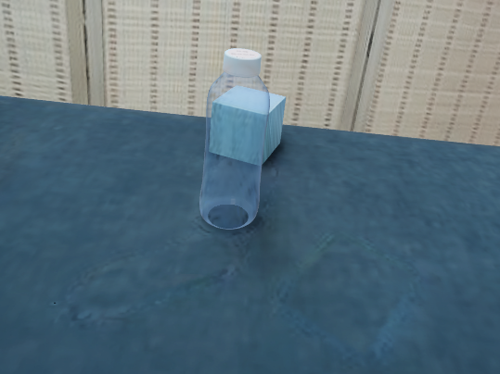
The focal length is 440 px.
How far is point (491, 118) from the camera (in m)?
0.983
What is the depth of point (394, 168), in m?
0.573
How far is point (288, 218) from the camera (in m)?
0.449
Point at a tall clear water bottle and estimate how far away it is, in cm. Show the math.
Location: (231, 205)
Opposite edges: (205, 149), (263, 154)
Size in the image = √((263 − 205)² + (154 − 149)²) = 58 px
Real size ≈ 5.2 cm
Distance from the camera = focal length × real size ÷ size in the image = 440 × 5.2 ÷ 58 = 39.4 cm
